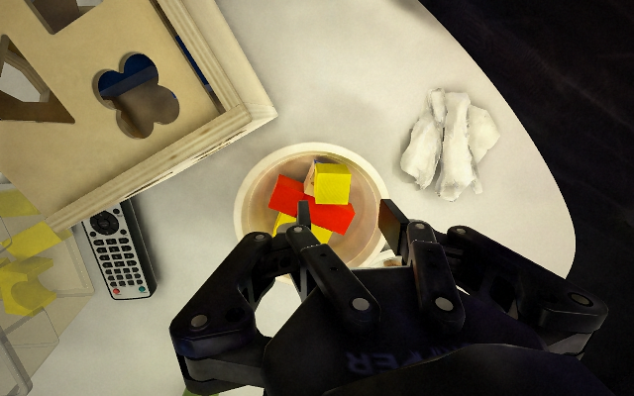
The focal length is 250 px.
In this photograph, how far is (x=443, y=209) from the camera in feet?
1.033

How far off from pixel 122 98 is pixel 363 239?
28.3 centimetres

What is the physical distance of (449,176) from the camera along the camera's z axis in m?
0.265

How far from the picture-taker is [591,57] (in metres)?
0.963

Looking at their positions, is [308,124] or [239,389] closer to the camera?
[308,124]

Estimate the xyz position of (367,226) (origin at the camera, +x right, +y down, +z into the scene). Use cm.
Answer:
(5.6, 3.2, 28.3)

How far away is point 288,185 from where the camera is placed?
258 millimetres

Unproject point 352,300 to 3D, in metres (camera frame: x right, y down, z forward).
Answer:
(0.011, 0.031, 0.076)

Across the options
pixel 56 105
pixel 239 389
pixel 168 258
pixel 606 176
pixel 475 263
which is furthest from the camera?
pixel 606 176

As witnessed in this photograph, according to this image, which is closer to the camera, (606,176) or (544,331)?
(544,331)

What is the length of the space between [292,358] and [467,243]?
9.4 centimetres

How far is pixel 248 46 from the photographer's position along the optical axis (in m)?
0.247

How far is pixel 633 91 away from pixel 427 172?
1.428 meters

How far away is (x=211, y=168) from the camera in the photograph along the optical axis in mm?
285

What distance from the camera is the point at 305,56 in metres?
0.253

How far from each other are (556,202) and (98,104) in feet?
1.525

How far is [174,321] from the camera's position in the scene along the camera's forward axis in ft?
0.244
